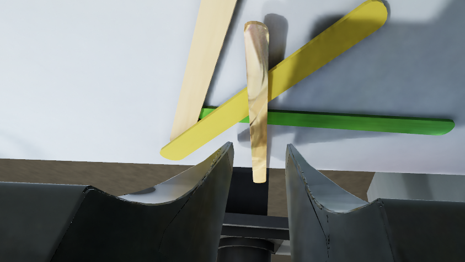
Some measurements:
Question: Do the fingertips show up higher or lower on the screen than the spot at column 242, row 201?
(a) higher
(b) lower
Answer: a

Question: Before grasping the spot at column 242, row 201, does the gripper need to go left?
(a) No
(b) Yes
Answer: b

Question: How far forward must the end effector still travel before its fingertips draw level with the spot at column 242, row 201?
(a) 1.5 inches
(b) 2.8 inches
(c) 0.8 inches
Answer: a

